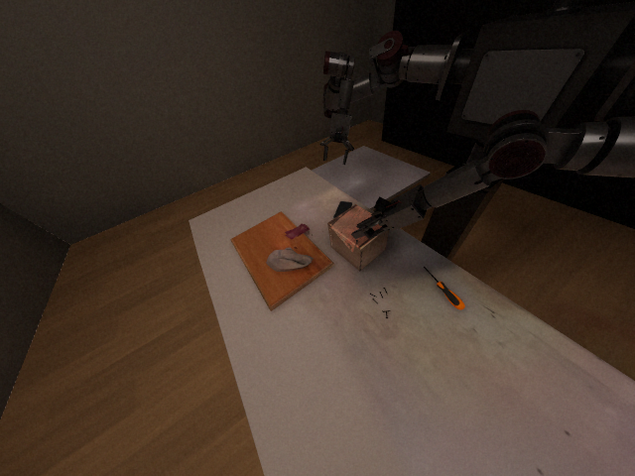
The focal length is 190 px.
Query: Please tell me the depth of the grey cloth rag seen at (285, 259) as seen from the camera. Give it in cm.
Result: 77.5 cm
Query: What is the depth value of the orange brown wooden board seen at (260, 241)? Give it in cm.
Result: 88.2 cm
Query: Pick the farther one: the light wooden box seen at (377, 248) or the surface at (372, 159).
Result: the surface at (372, 159)
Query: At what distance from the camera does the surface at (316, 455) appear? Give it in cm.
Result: 43.8 cm
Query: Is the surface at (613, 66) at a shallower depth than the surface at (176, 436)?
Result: yes
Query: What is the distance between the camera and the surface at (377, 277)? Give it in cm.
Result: 70.9 cm
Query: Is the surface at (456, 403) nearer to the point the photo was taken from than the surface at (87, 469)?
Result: yes
